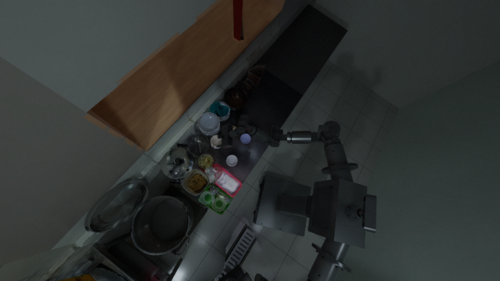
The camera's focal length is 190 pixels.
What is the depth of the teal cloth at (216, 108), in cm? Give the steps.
Physical size ≈ 15.8 cm
Opposite edges: (210, 105), (227, 113)
Apparent size = √((227 - 210)² + (113 - 105)²) = 19 px
Distance from the camera = focal length × physical size / apparent size = 190 × 15.8 / 19 = 158.0 cm
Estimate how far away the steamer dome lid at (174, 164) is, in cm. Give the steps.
Physical size ≈ 23.2 cm
Opposite edges: (165, 174), (189, 151)
Apparent size = √((189 - 165)² + (174 - 151)²) = 33 px
Distance from the camera = focal length × physical size / apparent size = 190 × 23.2 / 33 = 133.6 cm
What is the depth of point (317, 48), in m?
2.137
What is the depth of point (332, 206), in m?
1.027
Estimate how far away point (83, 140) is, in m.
0.713
